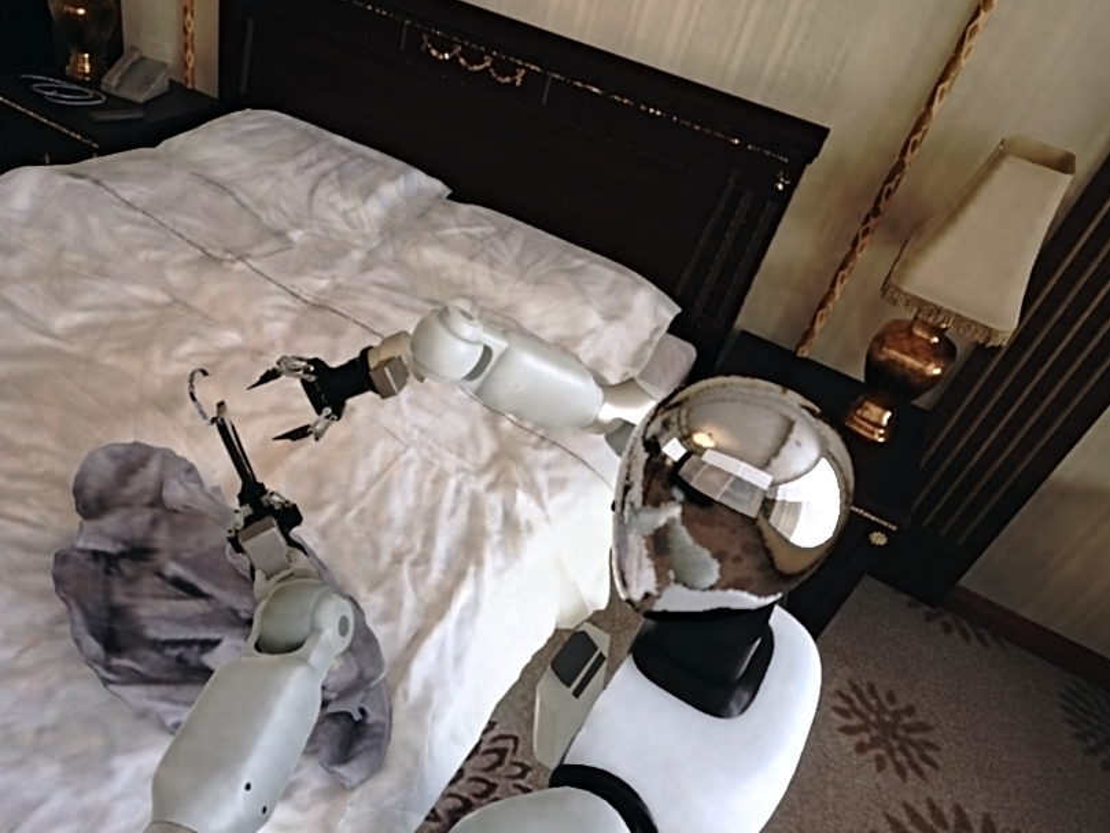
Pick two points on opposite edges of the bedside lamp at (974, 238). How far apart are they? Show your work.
Real span ≈ 61.9 cm
Opposite edges: (913, 400), (1015, 133)
Apparent span = √((1015 − 913)² + (400 − 133)²) = 286 px
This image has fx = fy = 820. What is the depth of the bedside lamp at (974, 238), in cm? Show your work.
Distance = focal length × real span ÷ apparent span = 820 × 61.9 ÷ 286 = 177.5 cm
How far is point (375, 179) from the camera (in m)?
2.574
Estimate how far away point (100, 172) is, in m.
2.299
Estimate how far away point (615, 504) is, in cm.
68.3
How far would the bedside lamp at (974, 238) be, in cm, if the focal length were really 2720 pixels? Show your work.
Distance = focal length × real span ÷ apparent span = 2720 × 61.9 ÷ 286 = 588.7 cm
